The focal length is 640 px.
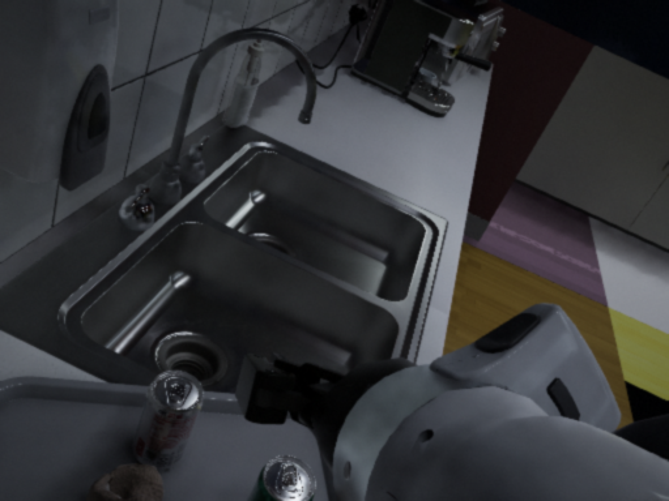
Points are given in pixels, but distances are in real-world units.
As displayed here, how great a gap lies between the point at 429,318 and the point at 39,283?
62.9cm

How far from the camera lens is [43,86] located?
2.076 ft

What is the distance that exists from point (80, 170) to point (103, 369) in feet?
0.806

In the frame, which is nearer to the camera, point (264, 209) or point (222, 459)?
point (222, 459)

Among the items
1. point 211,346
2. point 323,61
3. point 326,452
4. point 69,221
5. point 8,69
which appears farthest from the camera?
point 323,61

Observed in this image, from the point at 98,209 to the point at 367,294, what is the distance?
0.474 meters

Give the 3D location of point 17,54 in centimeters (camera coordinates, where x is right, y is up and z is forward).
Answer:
(-30.6, 19.0, 62.2)

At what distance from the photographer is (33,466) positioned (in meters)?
0.655

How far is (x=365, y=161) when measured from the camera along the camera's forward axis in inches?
62.42

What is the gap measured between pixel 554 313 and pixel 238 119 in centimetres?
125.1

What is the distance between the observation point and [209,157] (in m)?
1.310

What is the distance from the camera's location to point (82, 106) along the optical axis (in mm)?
674

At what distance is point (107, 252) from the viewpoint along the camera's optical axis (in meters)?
0.963

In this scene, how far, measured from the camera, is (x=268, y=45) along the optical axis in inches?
64.20

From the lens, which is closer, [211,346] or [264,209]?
[211,346]

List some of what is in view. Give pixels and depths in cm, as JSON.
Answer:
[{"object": "filter holder", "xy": [454, 54], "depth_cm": 199.4}, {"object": "faucet spout", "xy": [282, 41], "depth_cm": 101.8}, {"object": "drip tray", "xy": [439, 98], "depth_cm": 208.8}, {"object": "silver can", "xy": [171, 416], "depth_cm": 64.5}, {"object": "white soap bottle", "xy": [246, 75], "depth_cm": 139.4}, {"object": "espresso machine", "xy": [392, 26], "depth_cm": 197.1}]

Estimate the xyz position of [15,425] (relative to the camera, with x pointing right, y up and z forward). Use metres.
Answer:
(-0.339, -0.186, 0.683)

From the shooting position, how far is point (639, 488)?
15.0 centimetres
